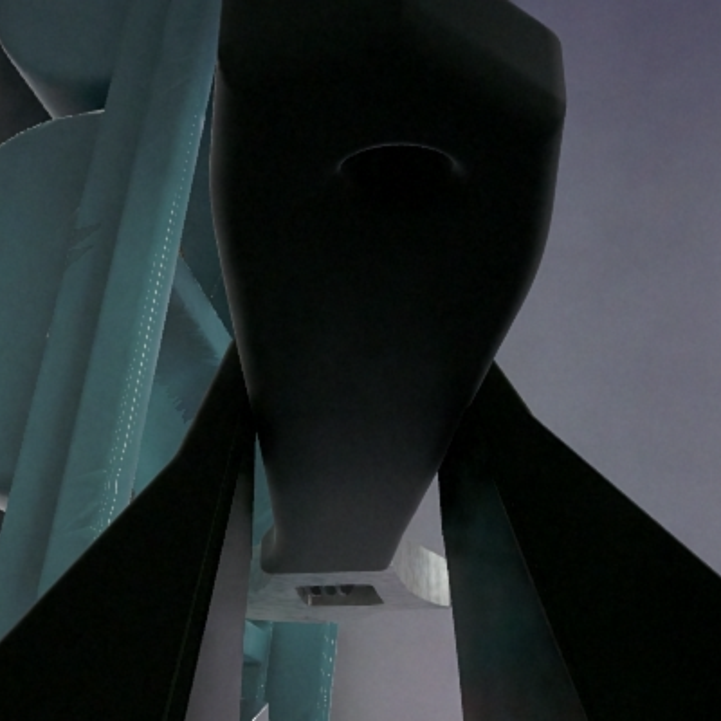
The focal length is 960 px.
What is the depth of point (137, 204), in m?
0.228
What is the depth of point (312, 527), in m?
0.144
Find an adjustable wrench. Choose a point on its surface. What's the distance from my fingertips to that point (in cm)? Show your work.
Where the fingertips would meet: at (347, 412), depth ≈ 12.9 cm
Adjustable wrench: at (325, 238), depth ≈ 7.1 cm
Forward = object depth - fingertip depth = 7.1 - 12.9 = -5.8 cm
Right of the fingertips ≈ -0.4 cm
Down from the fingertips ≈ -1.6 cm
Distance = √(forward² + right² + down²) = √((-5.8)² + (-0.4)² + (-1.6)²) = 6.0 cm
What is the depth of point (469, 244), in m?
0.071
